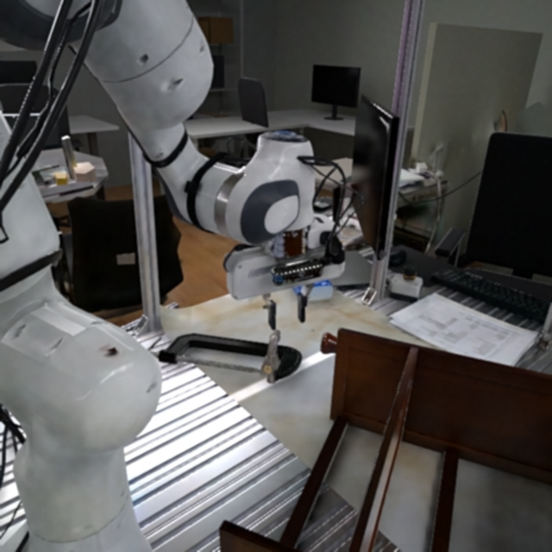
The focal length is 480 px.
1. At what distance from the camera does the black keyboard seen at column 467, row 285 appear? Use inches.
Around 54.0 inches.
2. Tell me how far into the scene the point at column 154, row 292 sits, measured from the camera. Use inches.
44.2 inches.
3. How far away does the printed paper sheets seen at column 492, row 342 sit from the point where this was shot? Use inches.
45.1 inches from the camera.
4. From where the camera sits, does the stop switch seen at column 399, row 291 lie nearer than the point at column 203, row 84?
no
5. At what distance from the camera does the point at column 457, row 501 appear? Use inches.
I'd say 29.3 inches.
6. Estimate the distance from the camera to the point at column 536, row 395. Use inches.
The point at column 536, row 395 sits about 28.5 inches away.
7. How far apart are the black keyboard seen at column 467, row 285 and the stop switch seen at column 399, row 291 in real space, point to point? Use inches.
It comes to 8.3 inches.
8. camera to the point at column 483, row 318 longer than camera to the point at column 507, row 159?
no
